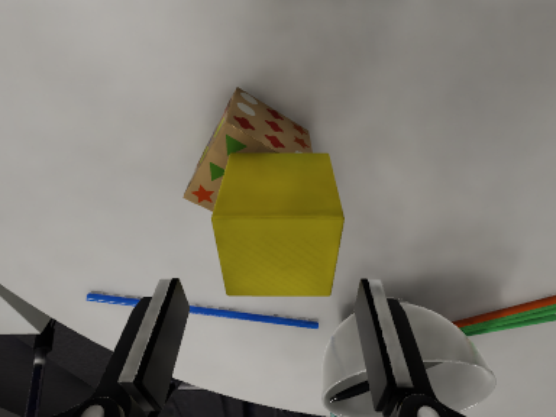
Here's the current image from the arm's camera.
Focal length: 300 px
How much farther the wooden puzzle cube at (x=265, y=132) is than the yellow cube at (x=275, y=203) from the camera: 0.040 m.
Straight-line distance, the point at (x=527, y=151) to the yellow cube at (x=275, y=203): 0.199 m.
Along the camera's viewing axis, the point at (x=527, y=151) is 0.203 m out.
Along the camera's viewing axis, the orange stick at (x=543, y=301) is 0.304 m out.
The distance from the camera to the blue stick at (x=236, y=314) is 0.327 m.
The actual distance between the orange stick at (x=543, y=301) and the blue stick at (x=236, y=314) is close to 0.324 m.
The point at (x=78, y=10) and the point at (x=342, y=277) differ in depth, and the closer of them is the point at (x=78, y=10).
Looking through the camera, the point at (x=154, y=283) is about 0.303 m away.
